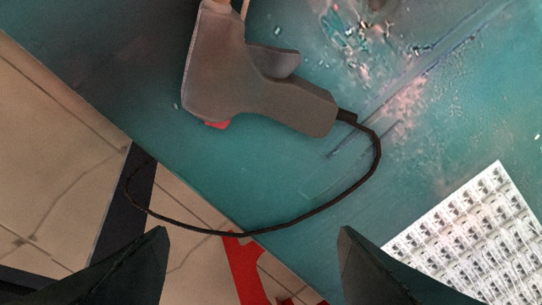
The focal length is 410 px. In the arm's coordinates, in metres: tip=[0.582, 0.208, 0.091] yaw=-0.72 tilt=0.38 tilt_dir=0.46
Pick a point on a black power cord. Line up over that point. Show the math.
Black power cord: at (310, 214)
Going straight down, the gripper lands at: (224, 83)
Error right in the picture ≈ 0.079 m
Error up in the picture ≈ -0.138 m
Picture right, in the arm's axes = (cos(yaw), sin(yaw)) = (cos(-0.72), sin(-0.72)) = (0.752, -0.659)
Picture up, in the arm's axes = (-sin(yaw), cos(yaw)) = (0.659, 0.752)
Move = error right × picture right + error up × picture up = 0.079 × (0.752, -0.659) + (-0.138) × (0.659, 0.752) = (-0.032, -0.156) m
Target = tip + move = (0.582, 0.208) + (-0.032, -0.156) = (0.550, 0.052) m
Length of the move = √((-0.032)² + (-0.156)²) = 0.159 m
Lined up to begin with (within 0.02 m)? 0.159 ≥ 0.02, so no
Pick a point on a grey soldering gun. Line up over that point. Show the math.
Grey soldering gun: at (278, 93)
Going straight down, the gripper lands at: (224, 83)
Error right in the picture ≈ 0.040 m
Error up in the picture ≈ -0.010 m
Picture right, in the arm's axes = (cos(yaw), sin(yaw)) = (cos(-0.72), sin(-0.72)) = (0.752, -0.659)
Picture up, in the arm's axes = (-sin(yaw), cos(yaw)) = (0.659, 0.752)
Move = error right × picture right + error up × picture up = 0.040 × (0.752, -0.659) + (-0.010) × (0.659, 0.752) = (0.023, -0.034) m
Target = tip + move = (0.582, 0.208) + (0.023, -0.034) = (0.605, 0.174) m
Length of the move = √(0.023² + (-0.034)²) = 0.041 m
Lined up to begin with (within 0.02 m)? 0.041 ≥ 0.02, so no
